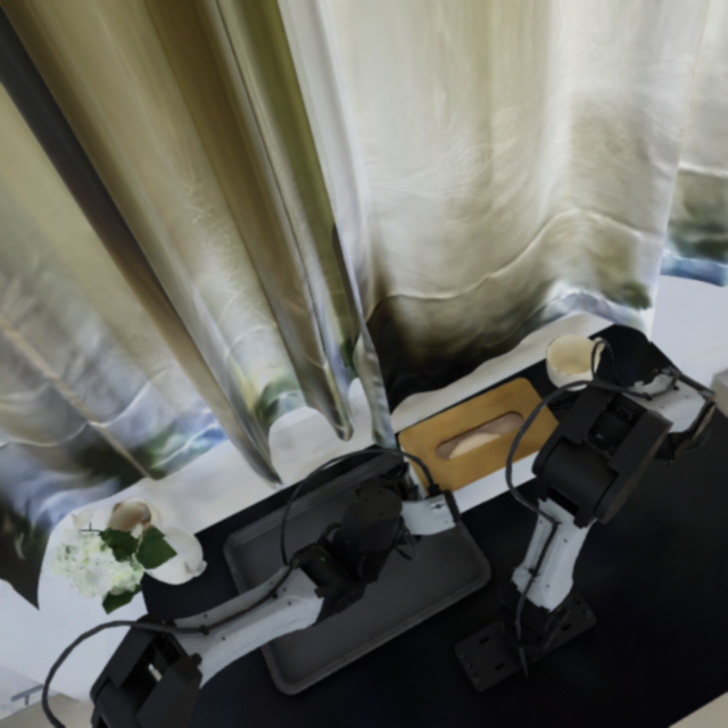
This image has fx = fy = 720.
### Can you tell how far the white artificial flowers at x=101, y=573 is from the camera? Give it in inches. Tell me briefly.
In this image, the depth of the white artificial flowers at x=101, y=573 is roughly 36.0 in.

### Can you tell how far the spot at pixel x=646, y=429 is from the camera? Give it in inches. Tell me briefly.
In this image, the depth of the spot at pixel x=646, y=429 is roughly 28.7 in.

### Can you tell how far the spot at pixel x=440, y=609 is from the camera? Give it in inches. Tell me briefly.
In this image, the depth of the spot at pixel x=440, y=609 is roughly 42.3 in.

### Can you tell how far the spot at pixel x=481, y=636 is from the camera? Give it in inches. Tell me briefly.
In this image, the depth of the spot at pixel x=481, y=636 is roughly 40.7 in.

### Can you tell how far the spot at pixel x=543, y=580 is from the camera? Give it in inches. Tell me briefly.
In this image, the depth of the spot at pixel x=543, y=580 is roughly 34.3 in.

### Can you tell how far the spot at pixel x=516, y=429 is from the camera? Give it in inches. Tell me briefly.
In this image, the depth of the spot at pixel x=516, y=429 is roughly 41.8 in.

